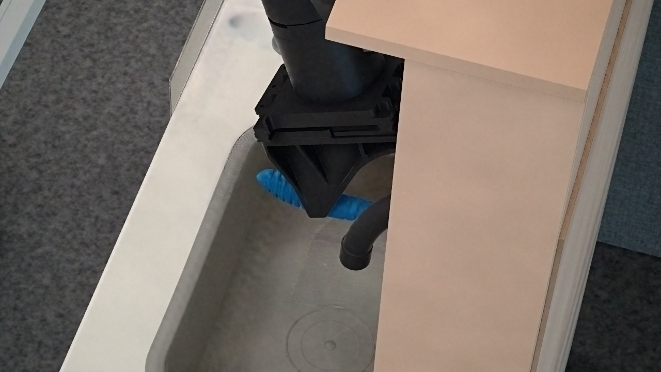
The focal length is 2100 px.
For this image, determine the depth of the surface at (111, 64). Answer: 228 cm
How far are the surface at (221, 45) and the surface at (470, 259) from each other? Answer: 47 cm
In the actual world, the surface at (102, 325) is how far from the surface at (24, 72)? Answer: 104 cm
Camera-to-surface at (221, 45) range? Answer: 141 cm
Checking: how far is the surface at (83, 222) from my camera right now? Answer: 215 cm
